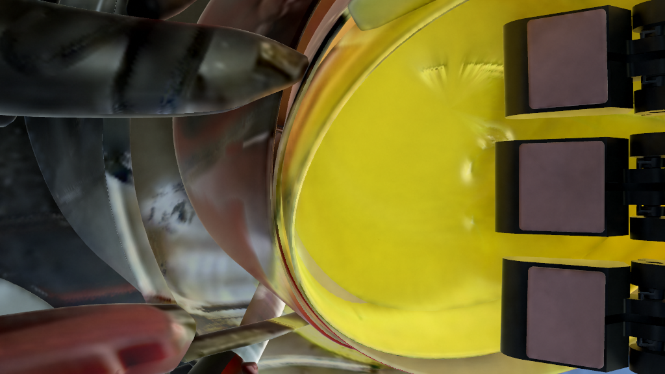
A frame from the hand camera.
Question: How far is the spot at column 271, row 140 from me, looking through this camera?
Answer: 15.3 cm.

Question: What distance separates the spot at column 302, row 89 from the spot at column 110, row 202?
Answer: 5.8 cm.

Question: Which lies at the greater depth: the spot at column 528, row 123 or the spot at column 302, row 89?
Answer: The spot at column 528, row 123.

